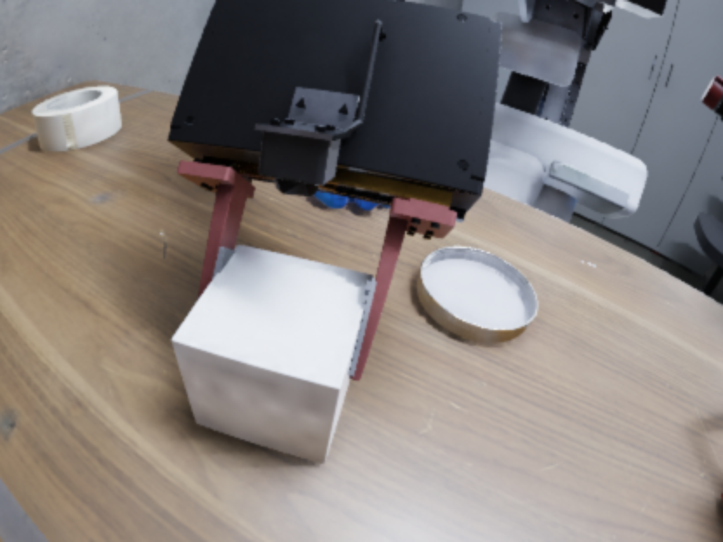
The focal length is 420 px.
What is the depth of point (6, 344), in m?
0.220
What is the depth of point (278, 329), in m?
0.161
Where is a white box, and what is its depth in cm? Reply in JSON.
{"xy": [282, 343], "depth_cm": 15.6}
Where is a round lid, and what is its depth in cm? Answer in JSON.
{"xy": [466, 282], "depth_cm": 28.9}
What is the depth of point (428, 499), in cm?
17.3
